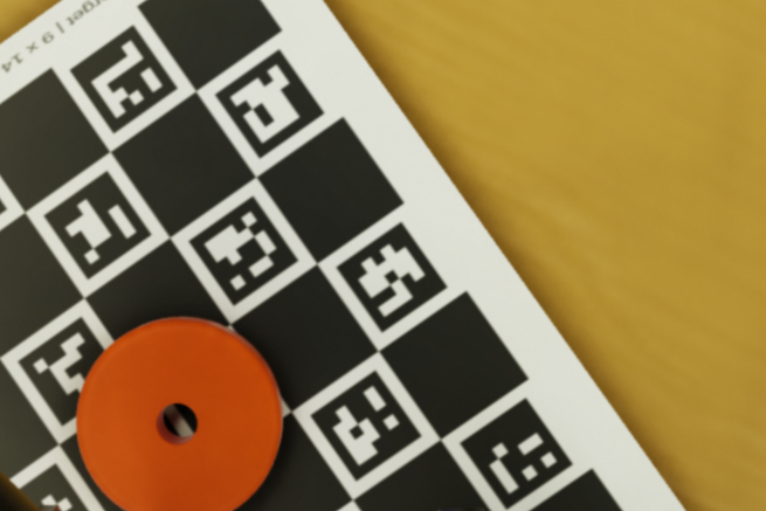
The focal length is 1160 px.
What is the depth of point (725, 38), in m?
0.23
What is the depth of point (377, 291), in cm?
21.8
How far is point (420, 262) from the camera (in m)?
0.22
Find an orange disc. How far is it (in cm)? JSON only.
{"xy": [129, 475], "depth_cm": 21.3}
